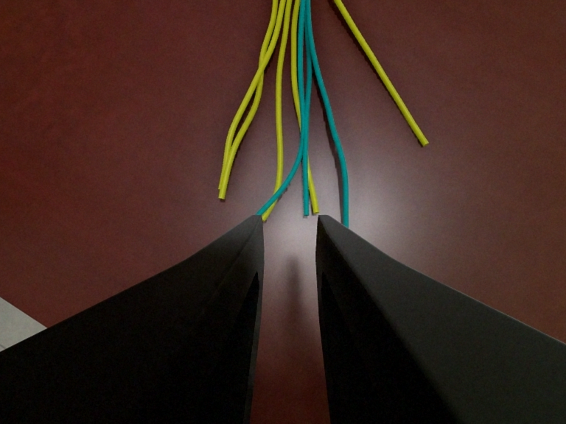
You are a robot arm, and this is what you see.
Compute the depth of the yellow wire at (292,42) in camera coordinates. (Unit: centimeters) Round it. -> Approximately 14 cm
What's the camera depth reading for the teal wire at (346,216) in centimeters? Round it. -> Approximately 12 cm
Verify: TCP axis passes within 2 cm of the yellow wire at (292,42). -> No
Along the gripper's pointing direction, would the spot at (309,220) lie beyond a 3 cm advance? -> Yes
